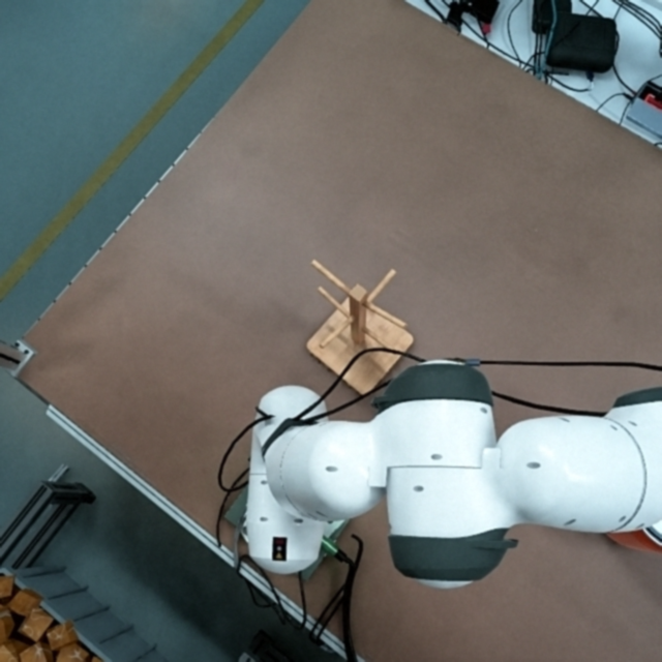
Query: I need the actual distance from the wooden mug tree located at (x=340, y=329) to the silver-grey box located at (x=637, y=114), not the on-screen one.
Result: approx. 0.86 m
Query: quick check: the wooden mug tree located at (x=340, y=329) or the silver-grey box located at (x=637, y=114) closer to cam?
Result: the wooden mug tree
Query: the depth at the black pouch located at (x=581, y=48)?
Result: approx. 1.43 m
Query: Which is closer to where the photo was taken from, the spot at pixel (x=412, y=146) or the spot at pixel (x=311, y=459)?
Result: the spot at pixel (x=311, y=459)
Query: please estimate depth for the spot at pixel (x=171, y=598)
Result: approx. 1.95 m
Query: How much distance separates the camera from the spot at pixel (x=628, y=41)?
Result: approx. 1.49 m
